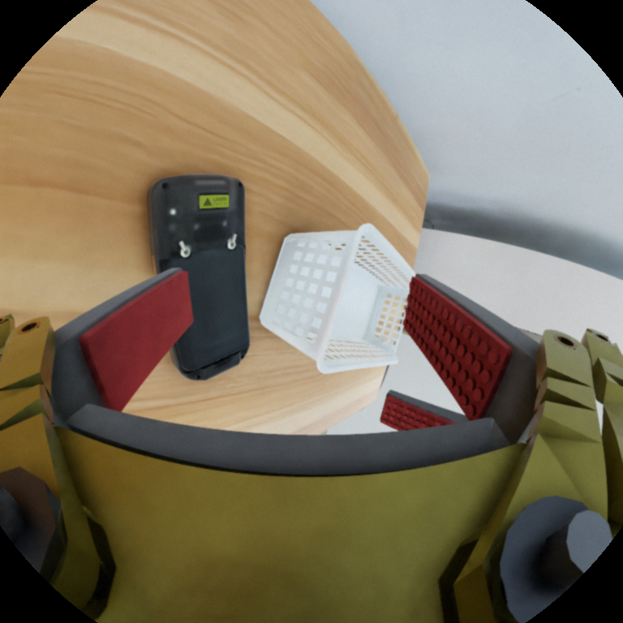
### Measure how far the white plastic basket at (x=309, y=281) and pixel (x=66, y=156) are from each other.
In the real scene, the white plastic basket at (x=309, y=281) and pixel (x=66, y=156) are separated by 0.205 m, point to point.

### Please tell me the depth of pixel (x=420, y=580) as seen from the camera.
The camera is separated from pixel (x=420, y=580) by 0.010 m.

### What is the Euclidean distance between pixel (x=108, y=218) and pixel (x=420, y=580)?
A straight line from pixel (x=108, y=218) to pixel (x=420, y=580) would be 0.191 m long.

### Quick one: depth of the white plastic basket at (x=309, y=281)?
The image puts the white plastic basket at (x=309, y=281) at a depth of 0.215 m.

